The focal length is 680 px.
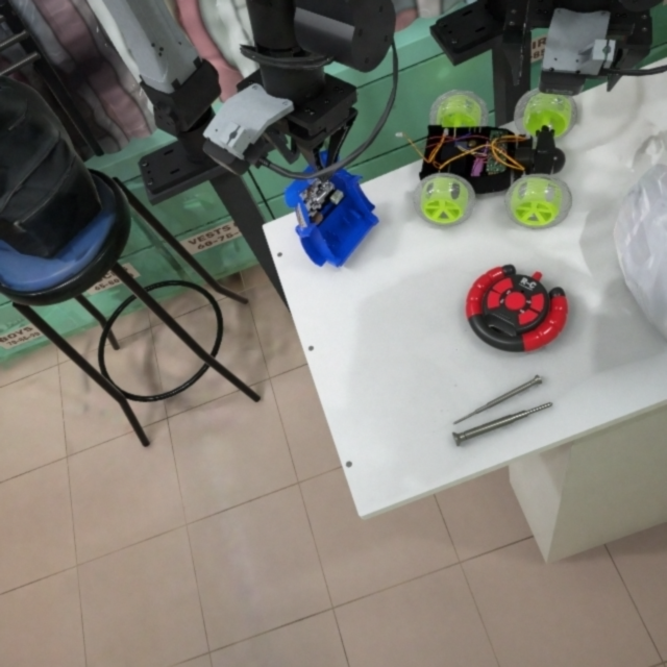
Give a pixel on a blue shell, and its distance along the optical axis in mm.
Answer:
[335, 228], 807 mm

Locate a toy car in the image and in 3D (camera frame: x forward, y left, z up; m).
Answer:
(461,186), at (0.745, -0.140, 0.162)

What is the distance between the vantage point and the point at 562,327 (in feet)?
2.26

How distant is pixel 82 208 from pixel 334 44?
35.22 inches

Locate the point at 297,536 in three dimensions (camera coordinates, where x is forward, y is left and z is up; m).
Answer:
(1.671, 0.089, -0.500)

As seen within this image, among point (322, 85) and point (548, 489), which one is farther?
point (548, 489)

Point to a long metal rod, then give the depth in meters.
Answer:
[499, 422], 0.672 meters

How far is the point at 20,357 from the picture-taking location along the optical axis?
213.8 centimetres

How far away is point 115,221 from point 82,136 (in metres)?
0.36

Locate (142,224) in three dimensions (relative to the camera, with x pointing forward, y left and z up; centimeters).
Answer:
(180.4, 50.9, 29.0)

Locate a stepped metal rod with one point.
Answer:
(514, 393)

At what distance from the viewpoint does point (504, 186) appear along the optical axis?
0.78 metres

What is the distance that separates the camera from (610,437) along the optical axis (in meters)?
0.78

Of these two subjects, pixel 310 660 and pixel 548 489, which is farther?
pixel 310 660

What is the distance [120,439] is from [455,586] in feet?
3.27

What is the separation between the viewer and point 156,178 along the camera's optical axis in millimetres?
941

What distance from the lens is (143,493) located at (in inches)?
71.81

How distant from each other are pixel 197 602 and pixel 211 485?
0.951ft

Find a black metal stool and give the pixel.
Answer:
(97,258)

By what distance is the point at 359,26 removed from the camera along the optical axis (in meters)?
0.50

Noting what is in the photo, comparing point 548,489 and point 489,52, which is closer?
point 548,489

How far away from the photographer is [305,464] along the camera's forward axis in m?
1.75
